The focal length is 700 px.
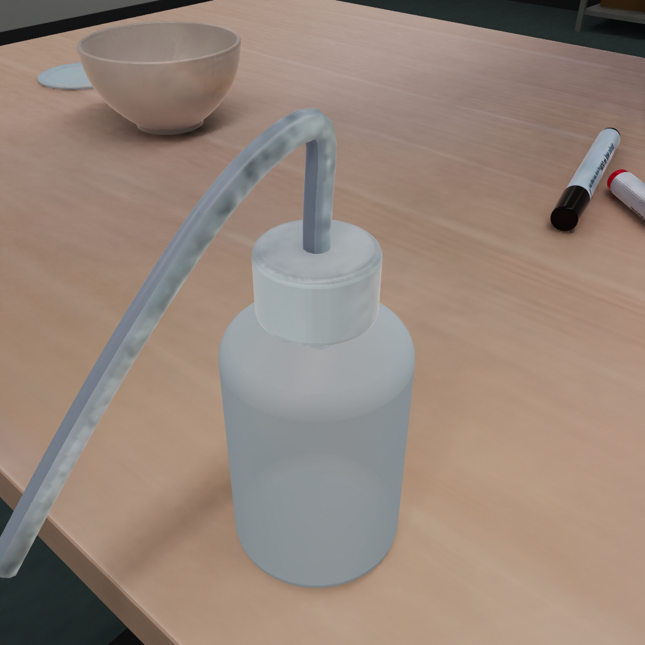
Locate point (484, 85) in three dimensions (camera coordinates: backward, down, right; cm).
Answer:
(-62.3, -21.1, 14.4)

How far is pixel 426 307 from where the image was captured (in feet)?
1.115

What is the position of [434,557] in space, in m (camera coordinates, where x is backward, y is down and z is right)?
(-0.225, 0.076, 0.036)

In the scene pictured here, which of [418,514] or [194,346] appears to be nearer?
[418,514]

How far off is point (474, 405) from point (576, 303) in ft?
0.318

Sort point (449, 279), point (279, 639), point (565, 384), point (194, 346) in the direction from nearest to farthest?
point (279, 639)
point (565, 384)
point (194, 346)
point (449, 279)

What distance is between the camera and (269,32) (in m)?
0.774

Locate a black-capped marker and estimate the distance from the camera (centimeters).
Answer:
[585,174], 42.8 centimeters

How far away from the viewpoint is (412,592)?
0.705 feet

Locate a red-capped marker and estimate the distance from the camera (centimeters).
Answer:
(619, 182), 42.8 centimeters

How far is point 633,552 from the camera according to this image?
227 mm

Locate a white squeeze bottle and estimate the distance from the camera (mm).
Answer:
(349, 412), 171 mm

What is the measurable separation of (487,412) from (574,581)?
77mm

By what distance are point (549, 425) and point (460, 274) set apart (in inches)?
4.46

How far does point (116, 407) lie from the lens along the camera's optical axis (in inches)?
11.07

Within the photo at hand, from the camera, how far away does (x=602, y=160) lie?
450 millimetres

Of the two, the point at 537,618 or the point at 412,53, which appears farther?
the point at 412,53

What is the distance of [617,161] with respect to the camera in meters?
0.487

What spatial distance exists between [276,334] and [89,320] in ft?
0.610

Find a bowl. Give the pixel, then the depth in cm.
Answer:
(182, 84), 47.3 cm

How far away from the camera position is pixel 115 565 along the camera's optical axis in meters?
0.222
